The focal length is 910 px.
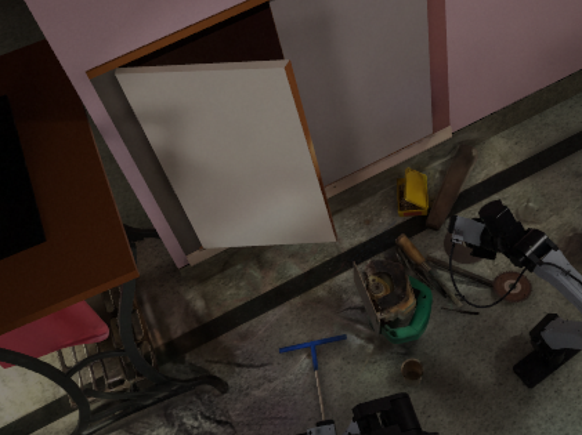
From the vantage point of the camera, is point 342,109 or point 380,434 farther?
point 342,109

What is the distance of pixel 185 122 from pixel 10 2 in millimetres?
1633

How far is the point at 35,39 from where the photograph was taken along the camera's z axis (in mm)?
3123

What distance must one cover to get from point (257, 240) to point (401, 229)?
424mm

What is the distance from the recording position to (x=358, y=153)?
93.27 inches

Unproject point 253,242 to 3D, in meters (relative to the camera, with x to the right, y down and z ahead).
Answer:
(-0.094, 0.063, 2.341)

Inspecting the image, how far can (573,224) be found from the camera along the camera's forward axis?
7.932 feet

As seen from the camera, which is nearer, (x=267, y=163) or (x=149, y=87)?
(x=149, y=87)

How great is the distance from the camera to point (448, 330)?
2324mm

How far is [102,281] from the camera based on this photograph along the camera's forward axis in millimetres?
1685

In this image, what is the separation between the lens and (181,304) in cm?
249.8

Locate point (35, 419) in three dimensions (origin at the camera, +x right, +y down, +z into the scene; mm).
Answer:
(-644, 509, 2400)

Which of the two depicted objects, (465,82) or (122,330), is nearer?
(122,330)

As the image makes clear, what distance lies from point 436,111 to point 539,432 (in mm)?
854

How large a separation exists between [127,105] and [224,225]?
1.612 feet

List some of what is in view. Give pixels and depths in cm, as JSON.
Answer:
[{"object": "cabinet door", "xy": [383, 97], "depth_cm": 222.9}, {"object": "brown elongated block", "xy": [466, 158], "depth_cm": 251.7}]

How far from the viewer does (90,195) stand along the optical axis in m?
1.790

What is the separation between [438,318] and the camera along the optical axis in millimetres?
2346
